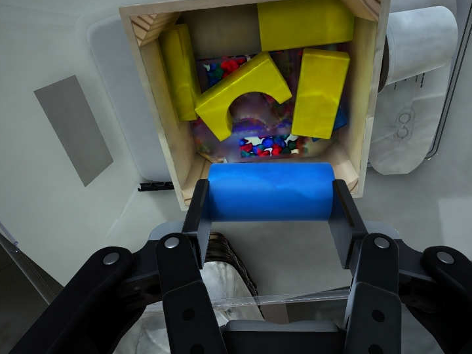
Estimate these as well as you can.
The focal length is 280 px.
1. Find the distance between the yellow arch and the camera. (in centimeters) Roughly is fine.
18 cm
2. Figure out whether the small beige box at pixel (231, 29) lies left or right of the hand.
left
3. How far am I from the yellow block at pixel (328, 80), measured at the fingertips? (in centimeters) Roughly is fine.
9 cm
